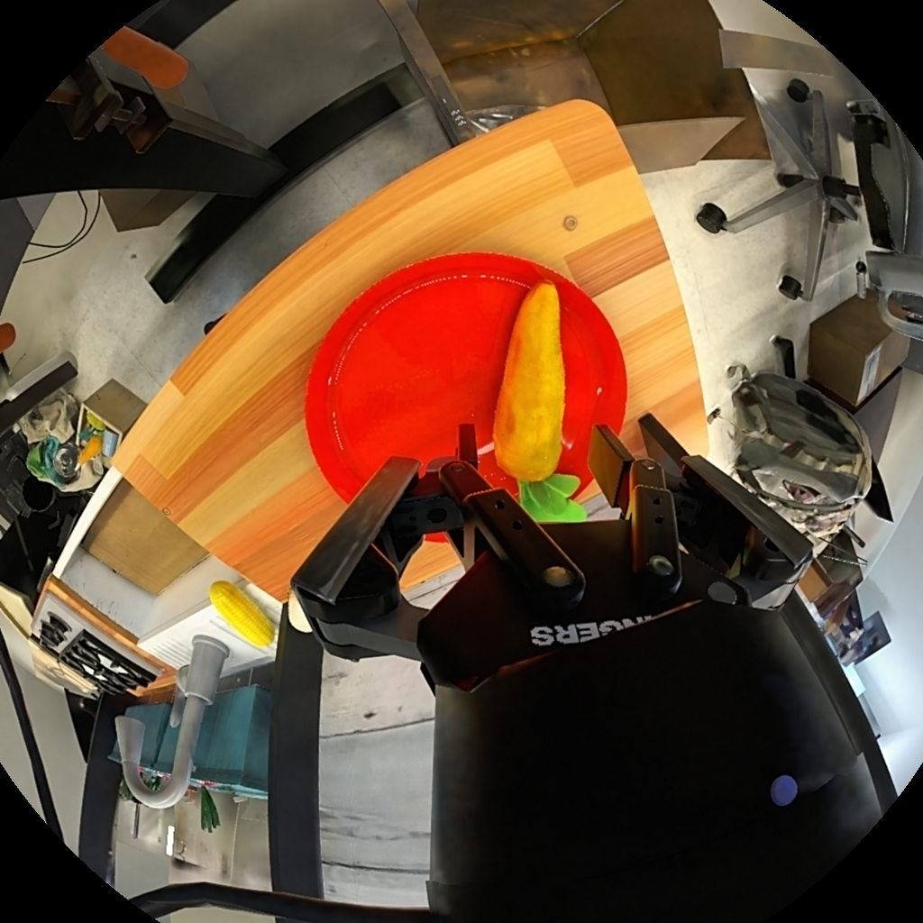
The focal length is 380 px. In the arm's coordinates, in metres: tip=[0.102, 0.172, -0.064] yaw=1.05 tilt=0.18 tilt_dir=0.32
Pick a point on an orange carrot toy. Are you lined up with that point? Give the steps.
Orange carrot toy: pixel (531, 444)
Spot straight below the gripper: (523, 422)
Gap right in the picture ≈ 0.004 m
Gap up in the picture ≈ -0.011 m
Picture right, in the arm's axes = (cos(yaw), sin(yaw)) = (cos(1.05), sin(1.05)) = (0.498, 0.867)
Picture up, in the arm's axes = (-sin(yaw), cos(yaw)) = (-0.867, 0.498)
Move = gap right × picture right + gap up × picture up = 0.004 × (0.498, 0.867) + (-0.011) × (-0.867, 0.498) = (0.012, -0.002) m
New position = tip + move = (0.102, 0.172) + (0.012, -0.002) = (0.114, 0.170) m
Length of the move = √(0.012² + (-0.002)²) = 0.012 m
Lined up (within 0.02 m)? 0.012 < 0.02, so yes
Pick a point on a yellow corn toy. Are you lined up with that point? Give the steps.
Yellow corn toy: pixel (246, 610)
Spot straight below the gripper: (523, 422)
Gap right in the picture ≈ -0.221 m
Gap up in the picture ≈ -0.175 m
Picture right, in the arm's axes = (cos(yaw), sin(yaw)) = (cos(1.05), sin(1.05)) = (0.498, 0.867)
Picture up, in the arm's axes = (-sin(yaw), cos(yaw)) = (-0.867, 0.498)
Move = gap right × picture right + gap up × picture up = -0.221 × (0.498, 0.867) + (-0.175) × (-0.867, 0.498) = (0.042, -0.279) m
New position = tip + move = (0.102, 0.172) + (0.042, -0.279) = (0.144, -0.107) m
Length of the move = √(0.042² + (-0.279)²) = 0.282 m
Lined up (within 0.02 m)? 0.282 ≥ 0.02, so no
